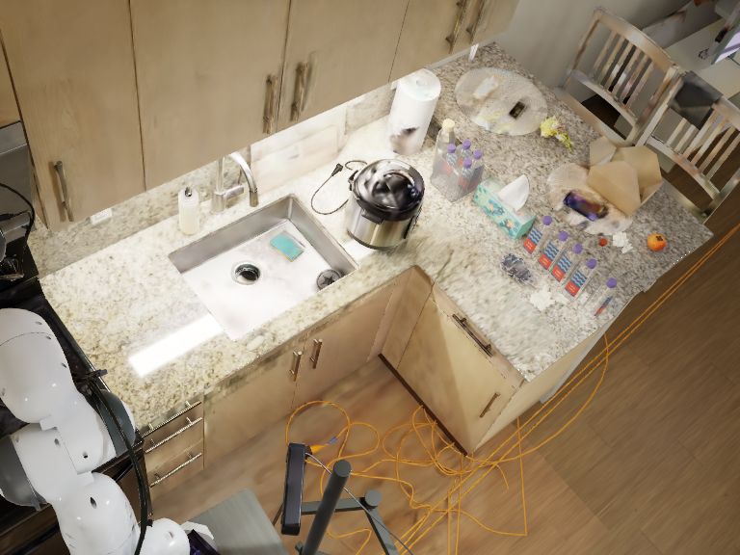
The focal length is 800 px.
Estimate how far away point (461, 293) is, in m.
2.761
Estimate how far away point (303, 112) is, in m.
2.239
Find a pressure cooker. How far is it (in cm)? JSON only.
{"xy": [391, 190], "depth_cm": 264.7}
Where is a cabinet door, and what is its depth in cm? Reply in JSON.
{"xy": [268, 403], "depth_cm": 295.2}
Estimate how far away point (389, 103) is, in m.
3.138
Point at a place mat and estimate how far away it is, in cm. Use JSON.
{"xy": [467, 115], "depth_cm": 308.0}
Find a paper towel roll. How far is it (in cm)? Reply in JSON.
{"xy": [400, 132], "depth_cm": 299.4}
